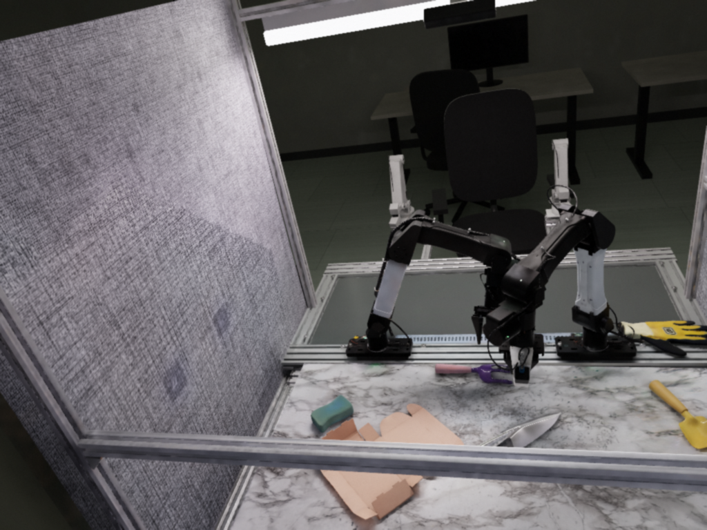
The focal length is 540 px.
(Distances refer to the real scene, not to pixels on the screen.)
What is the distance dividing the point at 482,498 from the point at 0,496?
95.1 cm

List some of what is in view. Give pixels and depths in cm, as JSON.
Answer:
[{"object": "purple garden fork", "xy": [487, 378], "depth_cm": 147.7}, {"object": "silver metal garden trowel", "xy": [526, 435], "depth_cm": 128.6}]

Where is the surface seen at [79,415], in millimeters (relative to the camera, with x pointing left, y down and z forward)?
(459, 253, 911)

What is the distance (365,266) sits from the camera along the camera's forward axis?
2.153 meters

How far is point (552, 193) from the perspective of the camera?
2076 mm

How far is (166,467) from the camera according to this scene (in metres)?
1.126

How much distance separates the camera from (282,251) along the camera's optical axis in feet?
5.802

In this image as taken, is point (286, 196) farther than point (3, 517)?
Yes

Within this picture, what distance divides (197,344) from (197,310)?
79mm

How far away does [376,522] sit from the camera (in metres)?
1.176

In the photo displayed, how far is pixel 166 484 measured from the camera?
1126mm

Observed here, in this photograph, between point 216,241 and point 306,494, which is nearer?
point 306,494

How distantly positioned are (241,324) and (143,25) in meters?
0.755

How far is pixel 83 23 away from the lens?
0.961 meters

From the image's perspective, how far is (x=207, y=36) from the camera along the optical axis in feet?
4.492

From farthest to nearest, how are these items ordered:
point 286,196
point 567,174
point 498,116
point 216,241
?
point 498,116, point 567,174, point 286,196, point 216,241

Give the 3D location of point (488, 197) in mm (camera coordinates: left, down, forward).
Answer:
(-725, -361, 2916)

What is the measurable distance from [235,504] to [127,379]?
1.566ft
